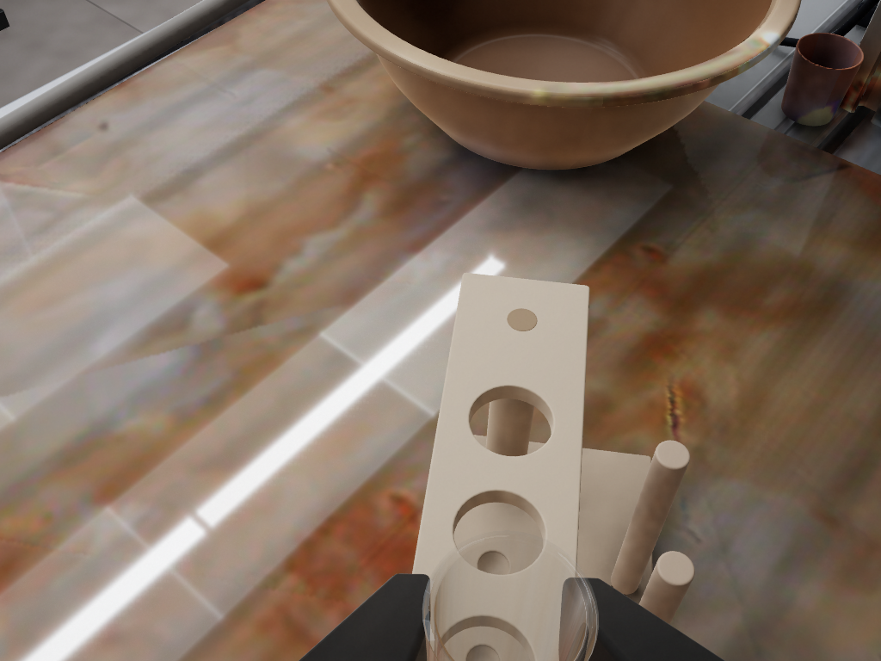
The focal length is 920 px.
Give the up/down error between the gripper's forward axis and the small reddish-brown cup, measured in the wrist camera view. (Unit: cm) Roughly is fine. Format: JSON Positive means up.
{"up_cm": 9}
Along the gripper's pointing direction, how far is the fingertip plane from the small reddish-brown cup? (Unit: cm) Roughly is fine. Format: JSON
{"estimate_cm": 34}
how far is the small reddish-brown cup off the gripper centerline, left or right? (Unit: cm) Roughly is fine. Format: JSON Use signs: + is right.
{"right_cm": 17}
